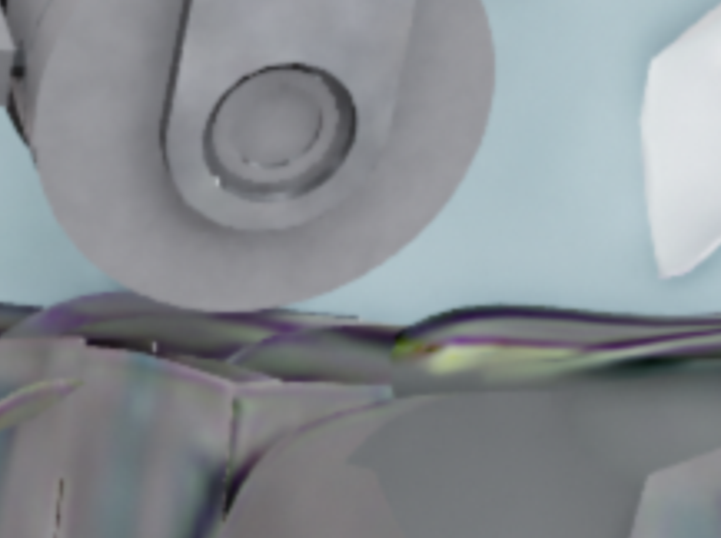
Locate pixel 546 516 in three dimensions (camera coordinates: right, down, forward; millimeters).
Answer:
(59, 78, 455)

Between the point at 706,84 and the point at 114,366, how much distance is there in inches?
9.54

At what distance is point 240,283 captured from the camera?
9.65 inches

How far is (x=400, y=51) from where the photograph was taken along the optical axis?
0.734 ft

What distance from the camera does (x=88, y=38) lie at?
21.0 centimetres

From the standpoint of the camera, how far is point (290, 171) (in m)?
0.233

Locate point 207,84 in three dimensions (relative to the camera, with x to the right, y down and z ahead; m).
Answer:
(-0.022, -0.027, 0.216)

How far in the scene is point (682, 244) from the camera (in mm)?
521

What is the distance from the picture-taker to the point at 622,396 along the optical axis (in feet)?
1.536

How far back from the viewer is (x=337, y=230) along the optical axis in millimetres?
245

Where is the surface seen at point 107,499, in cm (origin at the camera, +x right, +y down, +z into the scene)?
(-8.5, 7.8, 48.4)

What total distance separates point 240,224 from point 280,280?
0.70 inches

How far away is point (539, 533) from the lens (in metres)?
0.452

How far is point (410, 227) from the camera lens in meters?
0.250
